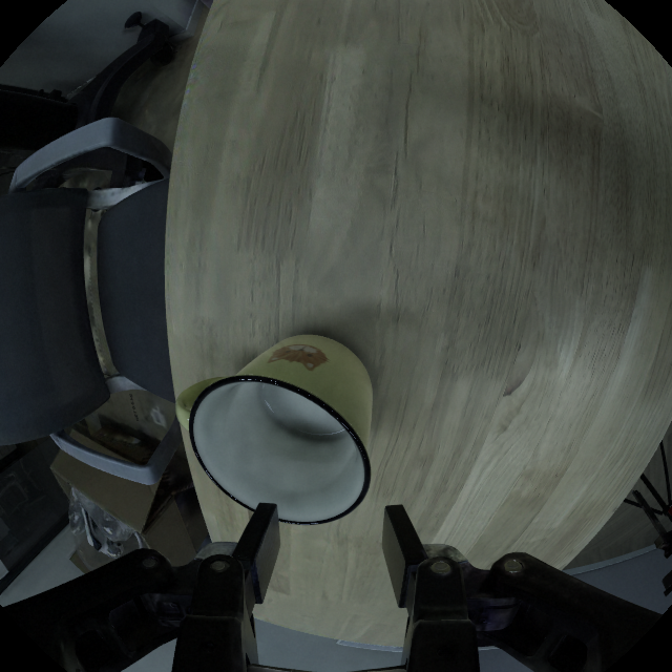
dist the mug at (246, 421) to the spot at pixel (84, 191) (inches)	25.1
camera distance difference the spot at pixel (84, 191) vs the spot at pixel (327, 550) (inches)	5.3
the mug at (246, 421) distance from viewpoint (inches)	7.3
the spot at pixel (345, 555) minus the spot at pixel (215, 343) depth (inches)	2.3
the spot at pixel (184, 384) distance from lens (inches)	9.4
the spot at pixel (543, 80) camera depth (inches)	4.4
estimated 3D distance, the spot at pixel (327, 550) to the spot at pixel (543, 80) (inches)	18.9
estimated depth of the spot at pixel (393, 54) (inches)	5.1
